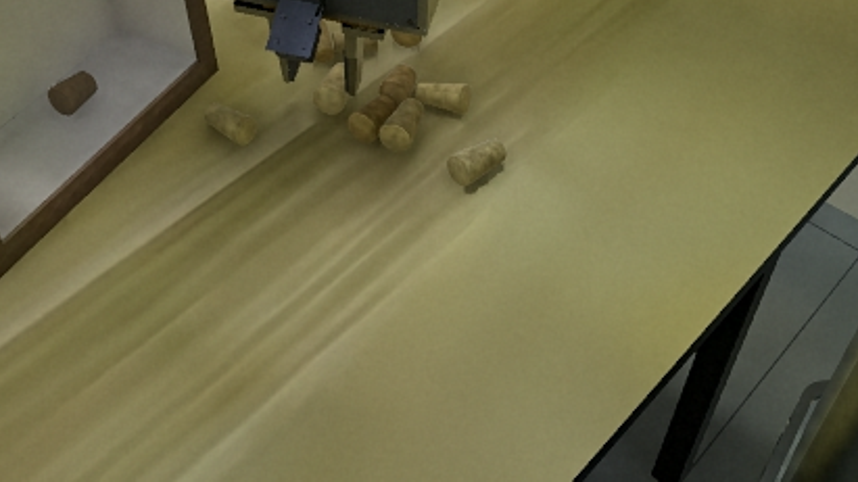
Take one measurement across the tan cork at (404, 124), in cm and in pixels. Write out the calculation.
True span ≈ 4.0 cm
Endpoints: (387, 148), (421, 102)
Apparent span = √((421 − 387)² + (148 − 102)²) = 57 px
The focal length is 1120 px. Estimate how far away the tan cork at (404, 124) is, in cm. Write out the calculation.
Distance from the camera = focal length × true span ÷ apparent span = 1120 × 4.0 ÷ 57 = 78.6 cm
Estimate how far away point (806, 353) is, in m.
1.551
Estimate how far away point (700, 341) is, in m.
0.669
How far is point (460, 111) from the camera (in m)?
0.766
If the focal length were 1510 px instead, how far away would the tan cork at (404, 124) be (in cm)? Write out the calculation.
Distance from the camera = focal length × true span ÷ apparent span = 1510 × 4.0 ÷ 57 = 106.0 cm
